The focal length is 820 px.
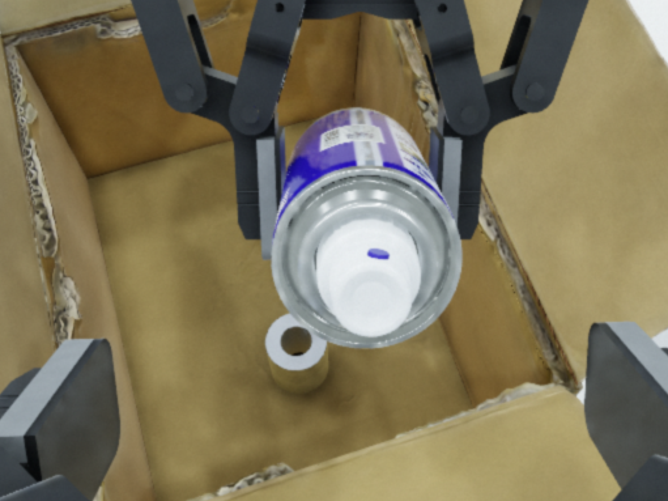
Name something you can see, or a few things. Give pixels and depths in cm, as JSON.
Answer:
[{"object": "hollow cylinder", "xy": [285, 344], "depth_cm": 52.6}, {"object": "blue spray can", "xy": [349, 224], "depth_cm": 18.0}]

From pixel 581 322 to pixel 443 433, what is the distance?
0.08 meters

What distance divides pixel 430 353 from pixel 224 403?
0.14m

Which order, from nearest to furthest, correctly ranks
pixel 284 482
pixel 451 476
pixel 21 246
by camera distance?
pixel 451 476 → pixel 284 482 → pixel 21 246

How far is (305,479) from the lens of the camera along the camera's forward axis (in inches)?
14.31

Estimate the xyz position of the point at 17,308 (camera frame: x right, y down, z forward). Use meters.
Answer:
(-0.139, 0.025, 0.362)

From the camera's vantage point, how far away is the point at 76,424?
126mm

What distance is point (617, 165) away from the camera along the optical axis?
36.0 centimetres

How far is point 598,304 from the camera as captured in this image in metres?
0.37

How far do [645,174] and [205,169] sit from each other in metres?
0.36

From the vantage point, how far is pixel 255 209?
0.24 m

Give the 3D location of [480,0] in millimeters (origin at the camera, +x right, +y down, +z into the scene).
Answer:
(77, -132, 430)

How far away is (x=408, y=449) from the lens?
1.203 feet

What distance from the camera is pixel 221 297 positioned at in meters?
0.57

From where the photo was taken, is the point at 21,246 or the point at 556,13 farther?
the point at 21,246

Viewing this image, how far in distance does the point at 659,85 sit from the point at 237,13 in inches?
11.18

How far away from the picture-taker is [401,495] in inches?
13.17

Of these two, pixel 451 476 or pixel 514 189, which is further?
pixel 514 189
